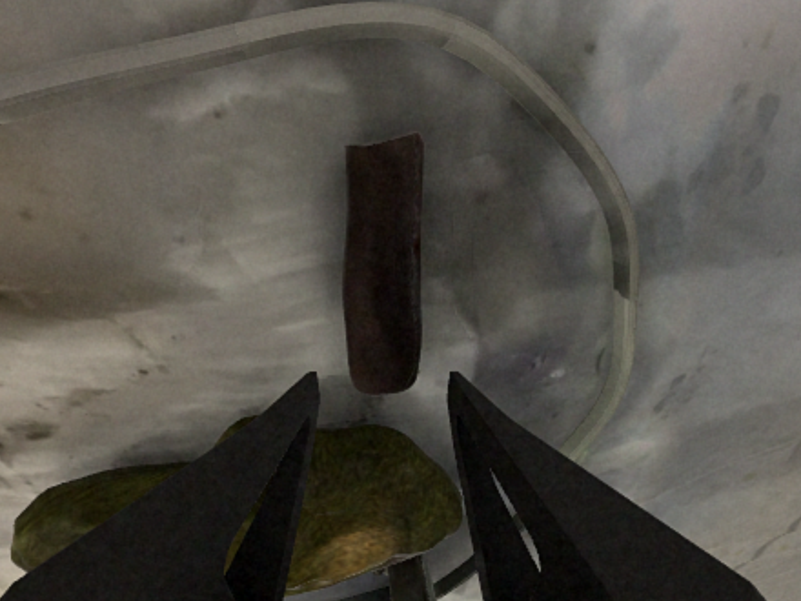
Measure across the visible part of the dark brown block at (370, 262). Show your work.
Real span ≈ 2.8 cm
Edge pixels: (342, 262), (422, 263)
Apparent span = √((422 − 342)² + (263 − 262)²) = 80 px
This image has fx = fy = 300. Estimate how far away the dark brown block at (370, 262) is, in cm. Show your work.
Depth = focal length × real span / apparent span = 300 × 2.8 / 80 = 10.5 cm
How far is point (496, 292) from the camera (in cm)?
14.1
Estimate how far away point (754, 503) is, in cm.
29.9
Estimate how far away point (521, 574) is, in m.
0.074
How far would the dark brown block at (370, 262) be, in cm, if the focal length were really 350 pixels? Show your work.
Depth = focal length × real span / apparent span = 350 × 2.8 / 80 = 12.2 cm
